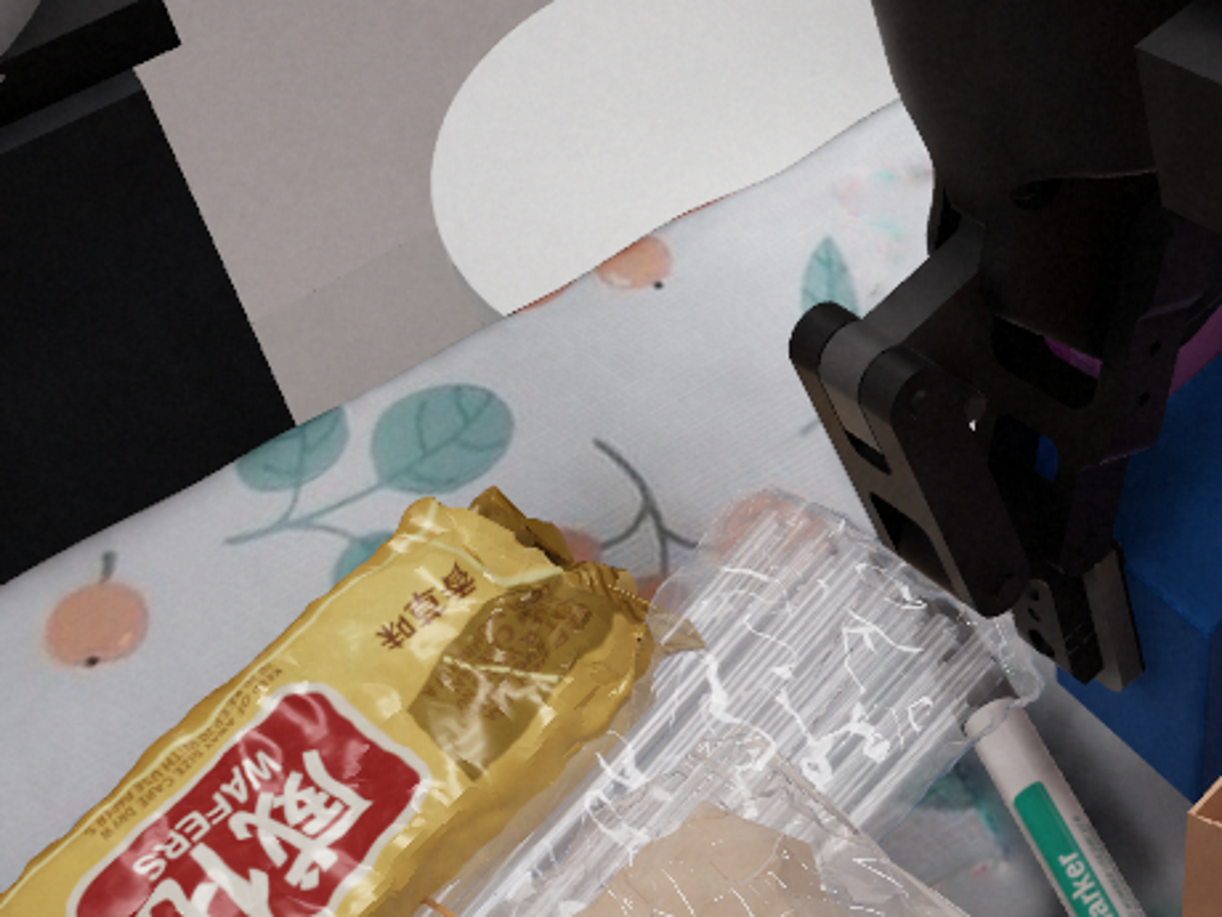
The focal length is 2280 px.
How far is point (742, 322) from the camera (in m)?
0.55
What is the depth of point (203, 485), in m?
0.55
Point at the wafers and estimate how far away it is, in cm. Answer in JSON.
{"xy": [266, 812], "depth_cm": 44.1}
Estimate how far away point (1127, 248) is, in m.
0.35
